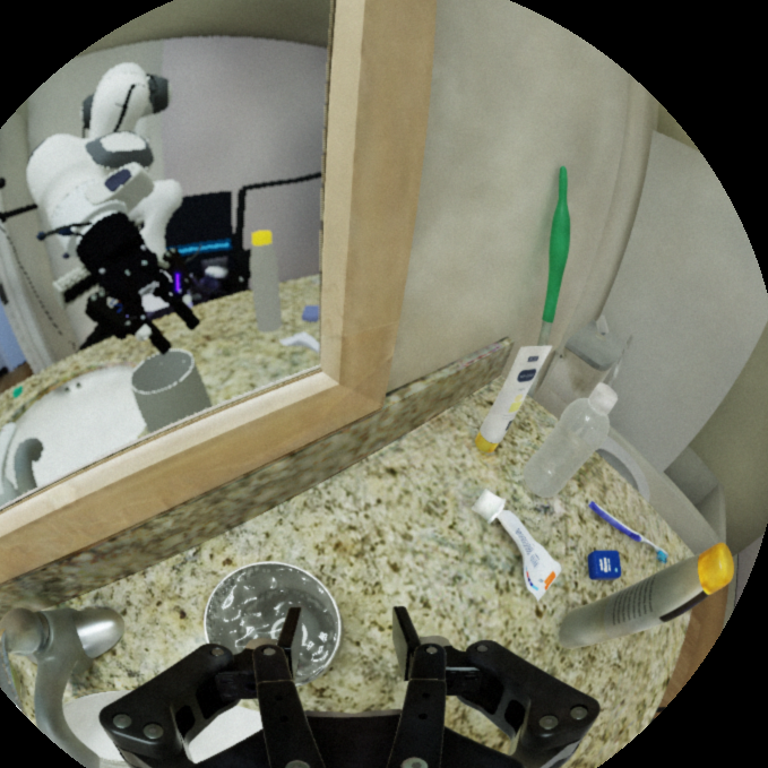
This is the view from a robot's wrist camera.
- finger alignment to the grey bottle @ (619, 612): 9 inches right, 2 inches down
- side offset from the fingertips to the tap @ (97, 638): 9 inches left
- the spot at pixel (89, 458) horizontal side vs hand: left
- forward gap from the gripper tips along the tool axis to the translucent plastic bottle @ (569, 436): 5 inches
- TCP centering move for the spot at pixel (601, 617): 9 inches right, 3 inches down
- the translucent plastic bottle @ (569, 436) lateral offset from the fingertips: 9 inches right
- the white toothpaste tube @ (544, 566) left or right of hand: right
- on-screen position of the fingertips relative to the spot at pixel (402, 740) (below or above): above
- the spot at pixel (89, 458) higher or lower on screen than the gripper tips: higher
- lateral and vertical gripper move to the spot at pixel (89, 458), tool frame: 7 inches left, 3 inches up
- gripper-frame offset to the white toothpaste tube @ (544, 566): 9 inches right, 2 inches down, 5 inches forward
